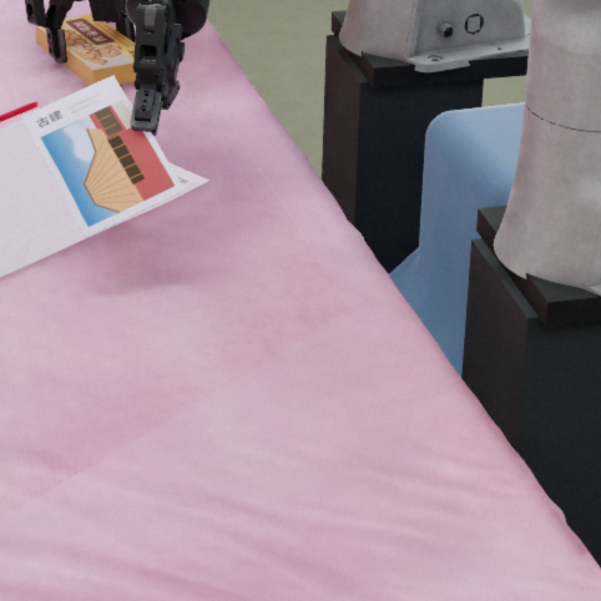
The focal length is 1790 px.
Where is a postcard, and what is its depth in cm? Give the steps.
Location: (86, 130)
Opposite edges: (54, 179), (144, 132)
Apparent span = √((144 - 54)² + (179 - 132)²) = 102 px
Actual span ≈ 8.8 cm
Distance = focal length · actual span / apparent span = 1790 · 8.8 / 102 = 154.4 cm
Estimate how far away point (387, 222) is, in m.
2.008
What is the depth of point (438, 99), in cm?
195.6
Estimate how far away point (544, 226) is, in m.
1.490
